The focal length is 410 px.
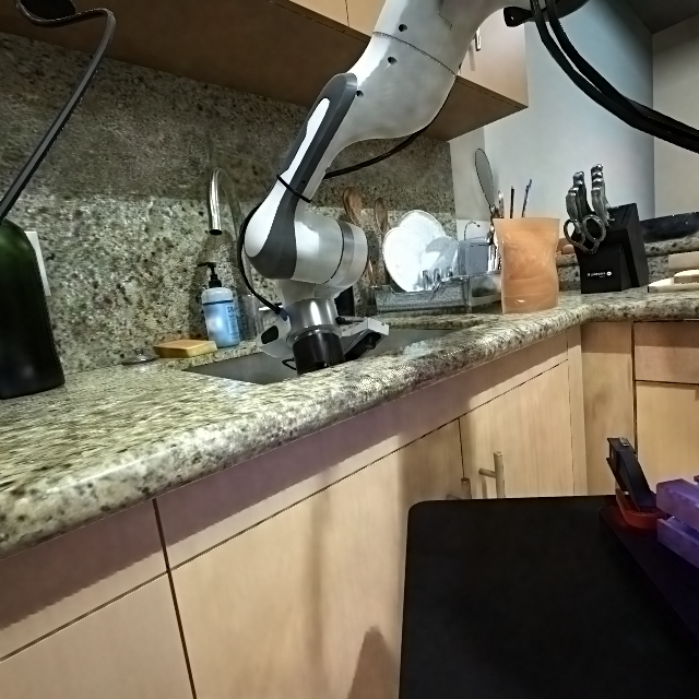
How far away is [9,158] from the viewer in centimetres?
69.5

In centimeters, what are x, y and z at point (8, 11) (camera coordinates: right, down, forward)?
(-54.5, -54.0, 65.6)

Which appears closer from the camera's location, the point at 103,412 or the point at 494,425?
the point at 103,412

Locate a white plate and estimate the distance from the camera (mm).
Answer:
[399,253], 1136 mm

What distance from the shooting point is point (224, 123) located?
3.111ft

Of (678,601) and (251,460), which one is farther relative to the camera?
(251,460)

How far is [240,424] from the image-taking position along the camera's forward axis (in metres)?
0.328

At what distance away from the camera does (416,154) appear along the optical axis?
1.412 metres

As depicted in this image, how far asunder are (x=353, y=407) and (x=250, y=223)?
0.952ft

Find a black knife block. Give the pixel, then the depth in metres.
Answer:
(600, 272), 1.061 metres

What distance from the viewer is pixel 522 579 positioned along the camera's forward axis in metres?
0.279

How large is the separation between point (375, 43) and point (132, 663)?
2.060ft

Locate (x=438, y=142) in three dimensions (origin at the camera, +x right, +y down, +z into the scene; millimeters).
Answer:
(324, -752, 1493)

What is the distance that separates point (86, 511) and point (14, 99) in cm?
79.8

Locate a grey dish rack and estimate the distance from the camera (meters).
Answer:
[475, 285], 0.932 meters

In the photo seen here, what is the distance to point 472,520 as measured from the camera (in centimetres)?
35.3

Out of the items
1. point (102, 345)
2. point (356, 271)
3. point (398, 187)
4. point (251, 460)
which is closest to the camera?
point (251, 460)

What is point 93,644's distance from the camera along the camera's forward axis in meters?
0.287

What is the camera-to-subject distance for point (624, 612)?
24.3cm

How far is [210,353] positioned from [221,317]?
8.9 cm
